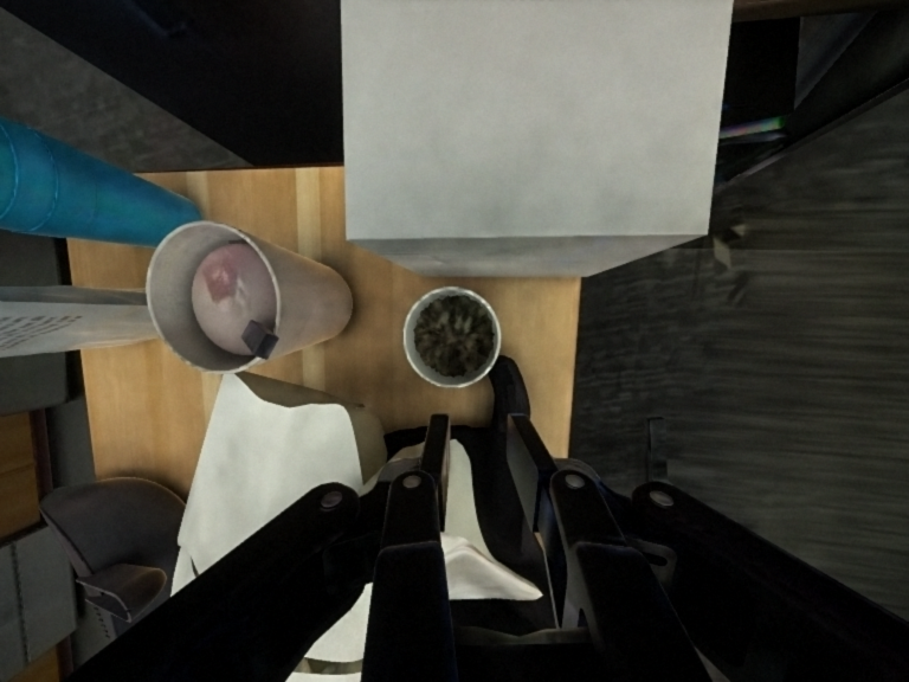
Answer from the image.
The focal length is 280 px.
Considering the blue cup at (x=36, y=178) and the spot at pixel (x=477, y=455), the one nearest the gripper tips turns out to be the spot at pixel (x=477, y=455).
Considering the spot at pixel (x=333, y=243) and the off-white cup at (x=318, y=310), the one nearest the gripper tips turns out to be the off-white cup at (x=318, y=310).
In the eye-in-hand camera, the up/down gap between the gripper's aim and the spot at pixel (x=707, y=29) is 15.7 cm up.
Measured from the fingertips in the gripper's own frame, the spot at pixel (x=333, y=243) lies 13.8 cm left, 10.0 cm up and 20.3 cm forward.
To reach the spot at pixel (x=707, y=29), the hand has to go right.
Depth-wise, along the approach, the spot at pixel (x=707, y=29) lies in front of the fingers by 2.3 cm.
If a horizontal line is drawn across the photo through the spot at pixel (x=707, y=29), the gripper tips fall below it.
